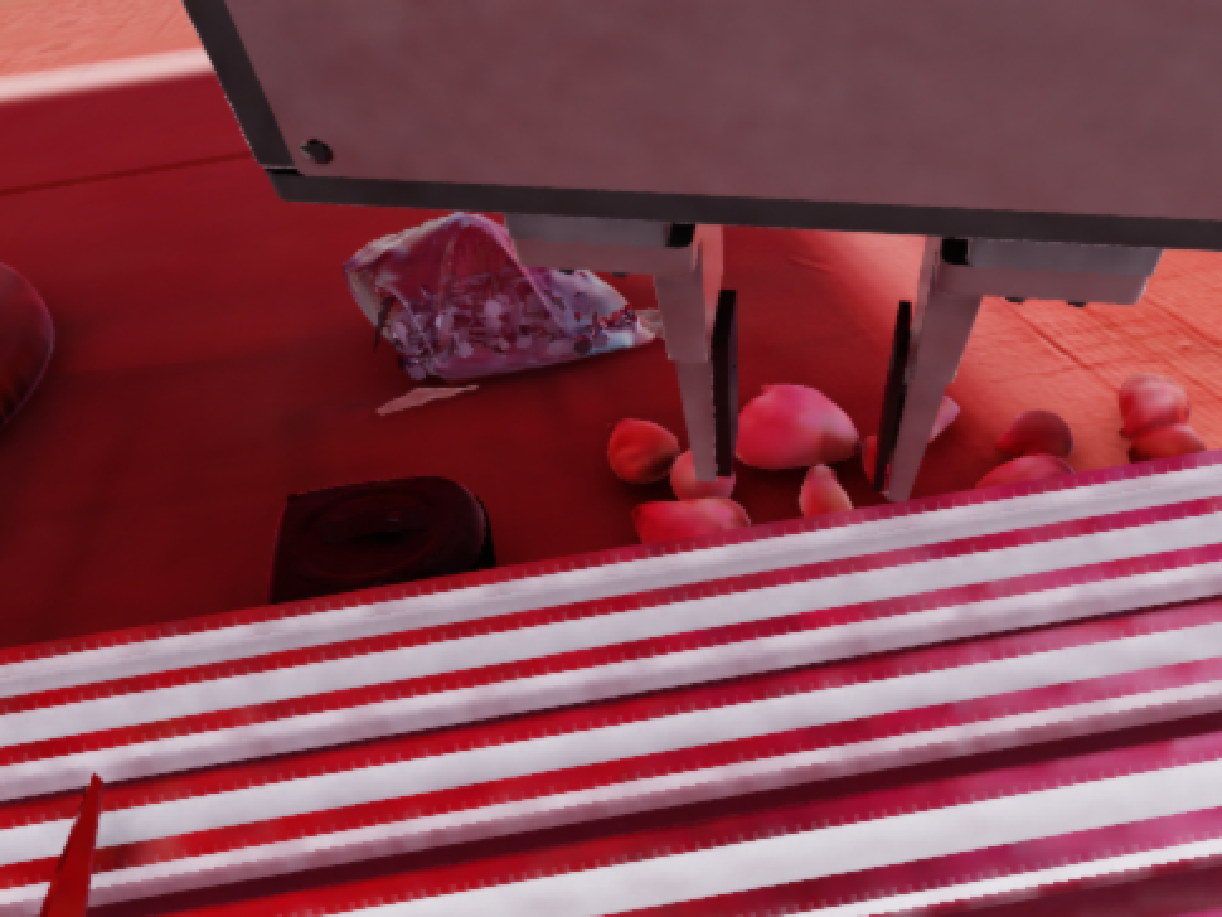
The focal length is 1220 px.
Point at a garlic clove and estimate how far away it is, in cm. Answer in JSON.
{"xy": [1036, 424], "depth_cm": 37.8}
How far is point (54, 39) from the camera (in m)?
1.42
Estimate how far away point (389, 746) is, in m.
0.23
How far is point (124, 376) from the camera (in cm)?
52.2
